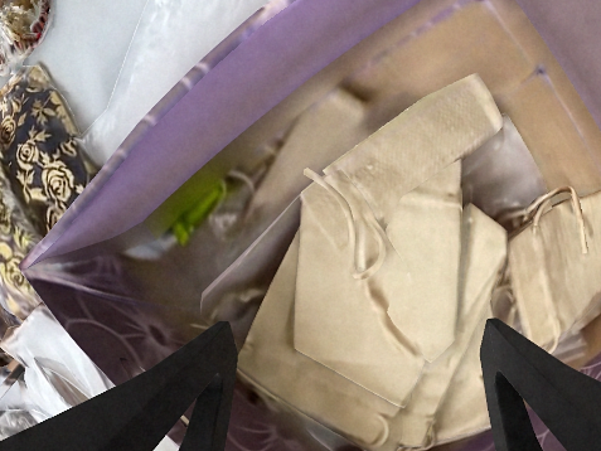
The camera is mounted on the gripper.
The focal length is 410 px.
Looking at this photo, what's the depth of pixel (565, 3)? That's 130 millimeters.
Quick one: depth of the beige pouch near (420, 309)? The camera is 177 millimeters from the beige pouch near (420, 309).
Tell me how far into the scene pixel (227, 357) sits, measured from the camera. Pixel (227, 357) sits about 107 millimeters away.
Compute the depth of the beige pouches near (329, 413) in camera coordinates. Estimated at 198 millimeters.
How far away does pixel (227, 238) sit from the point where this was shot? That's 222 millimeters.
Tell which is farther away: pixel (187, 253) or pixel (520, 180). Probably pixel (187, 253).
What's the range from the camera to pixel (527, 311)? Somewhere near 184 millimeters.
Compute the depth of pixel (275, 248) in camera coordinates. I'd say 200 millimeters.
